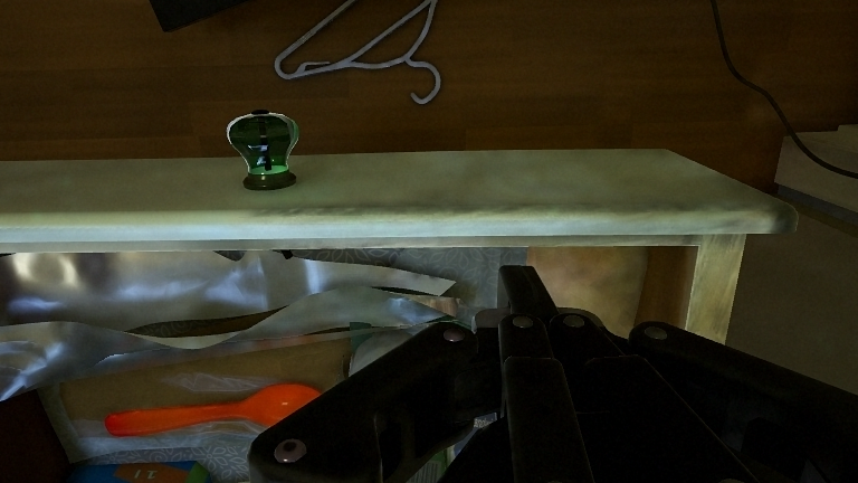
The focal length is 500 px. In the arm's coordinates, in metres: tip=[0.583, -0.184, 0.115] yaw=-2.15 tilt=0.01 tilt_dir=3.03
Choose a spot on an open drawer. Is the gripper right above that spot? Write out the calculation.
Open drawer: pixel (124, 193)
Spot straight below the gripper: (492, 242)
Offset right in the picture ≈ -0.170 m
Offset up in the picture ≈ 0.015 m
Picture right, in the arm's axes = (cos(yaw), sin(yaw)) = (cos(-2.15), sin(-2.15)) = (-0.547, -0.837)
Picture up, in the arm's axes = (-sin(yaw), cos(yaw)) = (0.837, -0.547)
Move = offset right × picture right + offset up × picture up = -0.170 × (-0.547, -0.837) + 0.015 × (0.837, -0.547) = (0.106, 0.134) m
Goal = tip + move = (0.583, -0.184) + (0.106, 0.134) = (0.689, -0.050) m
Length of the move = √(0.106² + 0.134²) = 0.171 m
Lined up (within 0.02 m)? 0.171 ≥ 0.02, so no
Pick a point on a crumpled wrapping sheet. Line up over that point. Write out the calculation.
Crumpled wrapping sheet: pixel (91, 295)
Spot straight below the gripper: (492, 242)
Offset right in the picture ≈ -0.237 m
Offset up in the picture ≈ -0.064 m
Picture right, in the arm's axes = (cos(yaw), sin(yaw)) = (cos(-2.15), sin(-2.15)) = (-0.547, -0.837)
Picture up, in the arm's axes = (-sin(yaw), cos(yaw)) = (0.837, -0.547)
Move = offset right × picture right + offset up × picture up = -0.237 × (-0.547, -0.837) + (-0.064) × (0.837, -0.547) = (0.076, 0.233) m
Goal = tip + move = (0.583, -0.184) + (0.076, 0.233) = (0.659, 0.049) m
Length of the move = √(0.076² + 0.233²) = 0.245 m
Lined up before moving (within 0.02 m)? 0.245 ≥ 0.02, so no
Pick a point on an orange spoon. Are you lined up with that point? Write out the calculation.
Orange spoon: pixel (279, 404)
Spot straight below the gripper: (492, 242)
Offset right in the picture ≈ -0.125 m
Offset up in the picture ≈ -0.141 m
Picture right, in the arm's axes = (cos(yaw), sin(yaw)) = (cos(-2.15), sin(-2.15)) = (-0.547, -0.837)
Picture up, in the arm's axes = (-sin(yaw), cos(yaw)) = (0.837, -0.547)
Move = offset right × picture right + offset up × picture up = -0.125 × (-0.547, -0.837) + (-0.141) × (0.837, -0.547) = (-0.050, 0.182) m
Goal = tip + move = (0.583, -0.184) + (-0.050, 0.182) = (0.533, -0.002) m
Length of the move = √((-0.050)² + 0.182²) = 0.189 m
Lined up (within 0.02 m)? 0.189 ≥ 0.02, so no
